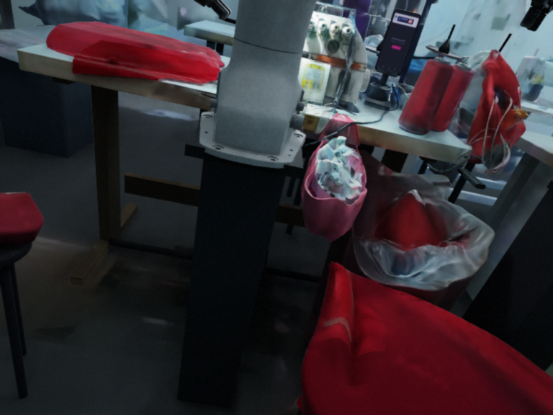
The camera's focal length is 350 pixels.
Prompt: Please report the distance between the lens and the red thread cone near (438, 76). Give it in metres. Digits only.
Response: 0.795

Prompt: Please report the distance between the lens and pixel (466, 195). Give it in metres. Digits only.
Response: 2.088

Prompt: Please report the distance between the lens and the black phone near (400, 19). Give it in metres. Digits only.
Response: 0.998

Prompt: Please report the distance between the lens and pixel (241, 152). Give it in metres. Digits only.
Response: 0.502

Prompt: Please report the distance between the lens and pixel (106, 104). Give it in metres. Digits only.
Response: 1.093

